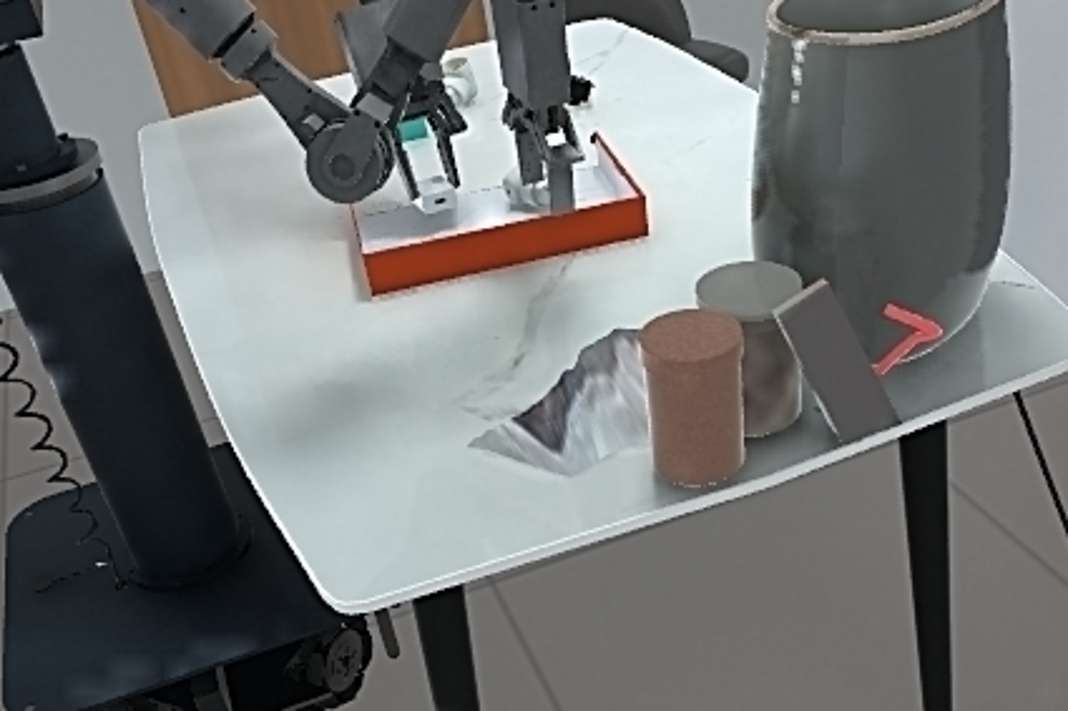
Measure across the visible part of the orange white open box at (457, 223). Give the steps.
True size ≈ 32.2 cm
Edges: (360, 248), (632, 180)
Size in pixels = √((632 − 360)² + (248 − 180)²) = 280 px
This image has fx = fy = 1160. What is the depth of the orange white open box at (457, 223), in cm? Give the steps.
Distance = focal length × true size / size in pixels = 1160 × 32.2 / 280 = 133.4 cm
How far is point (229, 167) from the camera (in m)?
1.606
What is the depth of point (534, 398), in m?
1.043
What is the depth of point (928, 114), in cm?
86.5
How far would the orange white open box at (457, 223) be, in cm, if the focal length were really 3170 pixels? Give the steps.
Distance = focal length × true size / size in pixels = 3170 × 32.2 / 280 = 364.6 cm
